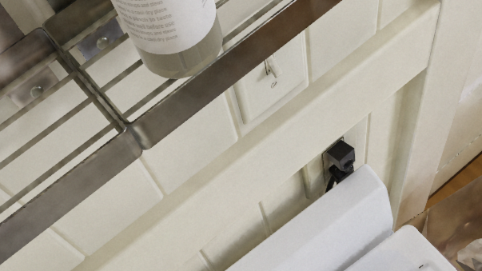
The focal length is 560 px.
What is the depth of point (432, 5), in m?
0.53
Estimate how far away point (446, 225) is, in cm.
89.5
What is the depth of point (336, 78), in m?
0.51
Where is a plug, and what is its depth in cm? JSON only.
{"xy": [336, 153], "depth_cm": 61.8}
